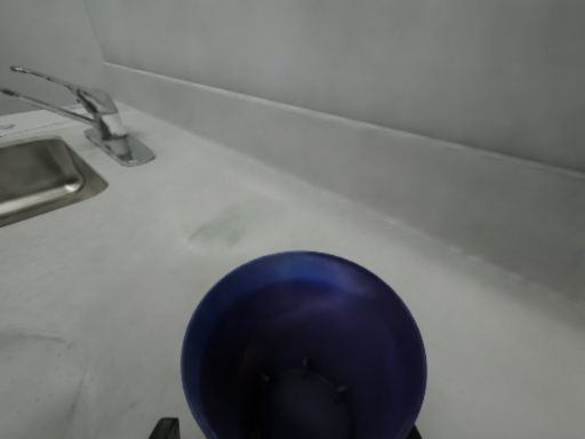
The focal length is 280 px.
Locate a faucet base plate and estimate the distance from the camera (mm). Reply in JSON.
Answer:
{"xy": [130, 148], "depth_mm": 497}

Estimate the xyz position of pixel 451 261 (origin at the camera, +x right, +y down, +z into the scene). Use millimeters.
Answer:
(161, 42, 283)

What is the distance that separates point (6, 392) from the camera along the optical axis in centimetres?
18.2

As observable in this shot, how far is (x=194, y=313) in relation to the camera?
0.319 feet

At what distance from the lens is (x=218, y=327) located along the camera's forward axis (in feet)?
0.37

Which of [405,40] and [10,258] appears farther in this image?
[10,258]

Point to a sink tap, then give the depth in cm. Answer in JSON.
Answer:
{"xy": [114, 122], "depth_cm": 51.3}

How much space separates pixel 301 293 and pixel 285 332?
0.03 meters

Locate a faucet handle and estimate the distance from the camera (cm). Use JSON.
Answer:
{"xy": [95, 97], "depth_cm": 47.7}

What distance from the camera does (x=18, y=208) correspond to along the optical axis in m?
0.62

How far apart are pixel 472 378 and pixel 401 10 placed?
0.31m

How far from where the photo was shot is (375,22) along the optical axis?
0.906ft

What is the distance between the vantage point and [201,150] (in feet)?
1.74

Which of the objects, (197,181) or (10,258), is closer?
(10,258)

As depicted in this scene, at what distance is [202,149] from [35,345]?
1.310 ft

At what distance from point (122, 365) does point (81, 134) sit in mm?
605

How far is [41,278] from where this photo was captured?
26.4 cm

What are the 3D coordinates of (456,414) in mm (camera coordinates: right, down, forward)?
(101, 119, 172)

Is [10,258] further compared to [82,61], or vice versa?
[82,61]

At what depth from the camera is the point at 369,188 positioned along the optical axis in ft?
1.13
